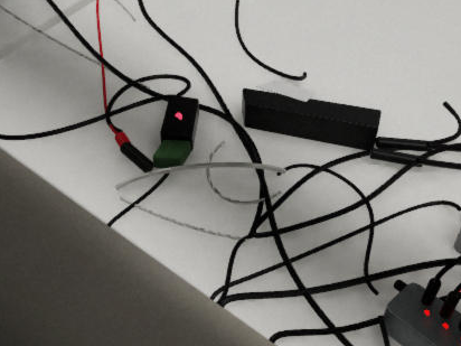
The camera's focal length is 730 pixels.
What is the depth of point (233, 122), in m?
0.684
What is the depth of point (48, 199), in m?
0.628
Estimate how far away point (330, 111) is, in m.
0.660
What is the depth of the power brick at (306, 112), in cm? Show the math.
True size ≈ 12.5 cm
Endpoints: (241, 99), (378, 127)
Size in the image = √((378 − 241)² + (127 − 99)²) = 140 px
Distance = focal length × true size / size in the image = 730 × 12.5 / 140 = 65.2 cm
